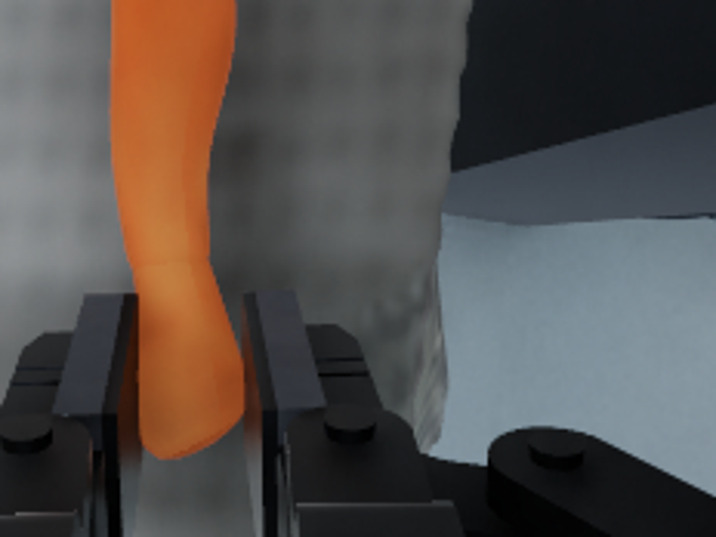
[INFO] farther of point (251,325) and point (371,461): Point (251,325).
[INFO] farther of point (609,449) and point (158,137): Point (158,137).
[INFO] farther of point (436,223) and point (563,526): Point (436,223).
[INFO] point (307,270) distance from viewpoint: 19.8 centimeters.
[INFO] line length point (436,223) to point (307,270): 2.3 centimeters.
